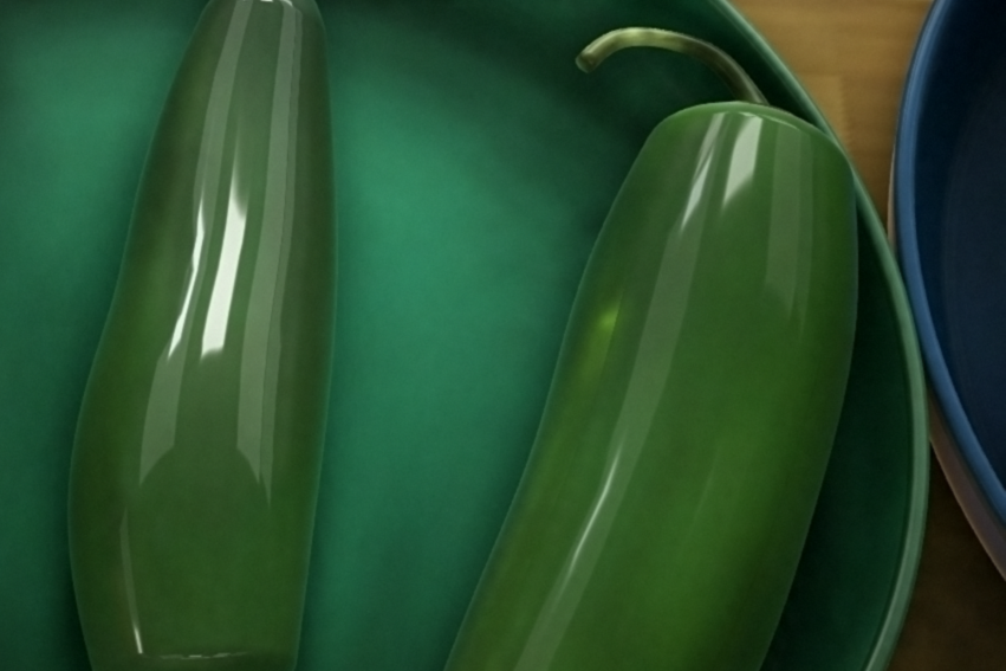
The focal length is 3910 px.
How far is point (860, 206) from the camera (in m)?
0.527
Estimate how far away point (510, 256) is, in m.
0.535
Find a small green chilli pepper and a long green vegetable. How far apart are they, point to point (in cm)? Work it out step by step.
Small green chilli pepper: pixel (225, 322), depth ≈ 48.9 cm
Long green vegetable: pixel (643, 408), depth ≈ 48.8 cm
Difference in the image plane ≈ 5.3 cm
Depth difference = 48.9 - 48.8 = 0.1 cm
Distance = sqrt(difference in the image plane^2 + depth difference^2) = sqrt(5.3^2 + 0.1^2) = 5.3 cm
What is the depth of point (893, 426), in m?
0.515
